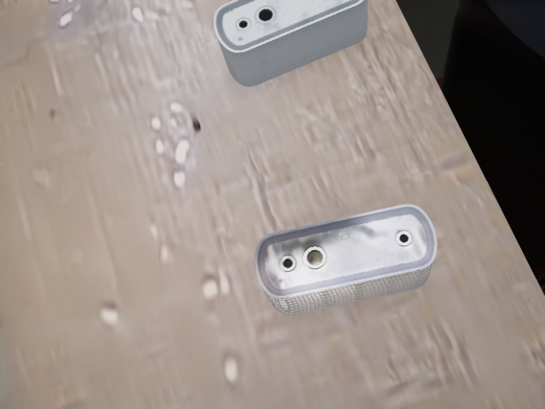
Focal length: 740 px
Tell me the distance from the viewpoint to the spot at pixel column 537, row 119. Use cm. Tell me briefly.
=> It's 50.9 cm away.
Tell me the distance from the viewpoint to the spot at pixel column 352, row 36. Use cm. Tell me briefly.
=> It's 48.9 cm away.
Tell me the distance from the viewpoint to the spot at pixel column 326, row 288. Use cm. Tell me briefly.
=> It's 39.8 cm away.
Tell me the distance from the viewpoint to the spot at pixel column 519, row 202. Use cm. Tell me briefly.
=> It's 63.9 cm away.
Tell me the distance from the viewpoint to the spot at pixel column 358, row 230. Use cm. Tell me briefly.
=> It's 40.7 cm away.
